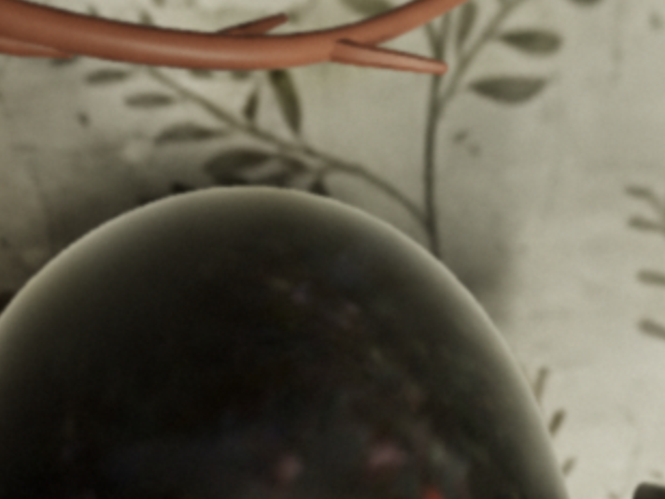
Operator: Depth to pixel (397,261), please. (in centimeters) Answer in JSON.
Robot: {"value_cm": 10.7}
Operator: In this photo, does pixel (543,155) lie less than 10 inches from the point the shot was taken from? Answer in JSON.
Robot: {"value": true}
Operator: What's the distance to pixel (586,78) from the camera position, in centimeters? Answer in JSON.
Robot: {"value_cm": 12.4}
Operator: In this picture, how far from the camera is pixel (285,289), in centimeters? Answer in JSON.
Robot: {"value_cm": 9.9}
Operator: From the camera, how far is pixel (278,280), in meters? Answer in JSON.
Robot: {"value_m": 0.100}
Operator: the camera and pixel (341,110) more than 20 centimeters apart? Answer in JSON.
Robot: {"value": false}
